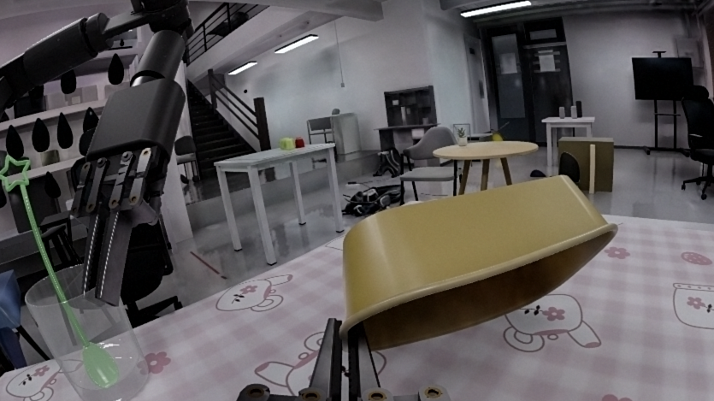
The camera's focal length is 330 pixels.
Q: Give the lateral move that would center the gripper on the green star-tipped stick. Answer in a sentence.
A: To line the gripper up with the green star-tipped stick, it needs to move 285 mm left.
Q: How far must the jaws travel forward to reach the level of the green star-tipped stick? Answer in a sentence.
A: Depth-wise, along the approach, the green star-tipped stick lies in front of the fingers by 36 mm.
